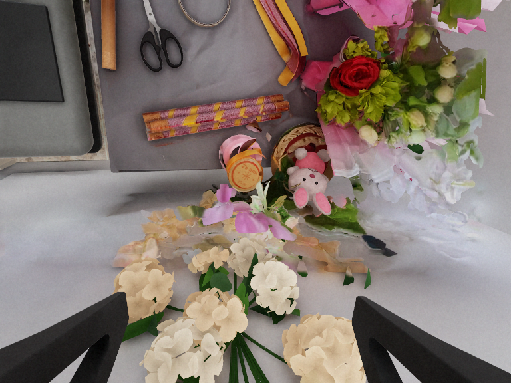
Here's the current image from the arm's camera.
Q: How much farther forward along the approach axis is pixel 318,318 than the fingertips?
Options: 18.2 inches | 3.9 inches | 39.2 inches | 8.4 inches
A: 3.9 inches
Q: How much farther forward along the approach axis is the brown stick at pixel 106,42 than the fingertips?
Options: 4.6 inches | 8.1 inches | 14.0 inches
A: 14.0 inches
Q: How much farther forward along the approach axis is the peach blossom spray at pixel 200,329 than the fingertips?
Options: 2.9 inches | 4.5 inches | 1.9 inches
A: 2.9 inches
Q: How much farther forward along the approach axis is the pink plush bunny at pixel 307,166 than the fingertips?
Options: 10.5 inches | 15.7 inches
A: 15.7 inches
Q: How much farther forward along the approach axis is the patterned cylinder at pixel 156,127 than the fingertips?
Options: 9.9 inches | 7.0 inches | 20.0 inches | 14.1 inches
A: 14.1 inches
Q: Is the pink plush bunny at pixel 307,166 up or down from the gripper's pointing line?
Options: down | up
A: down
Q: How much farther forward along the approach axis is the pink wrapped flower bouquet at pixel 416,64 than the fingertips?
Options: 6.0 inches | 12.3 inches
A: 12.3 inches
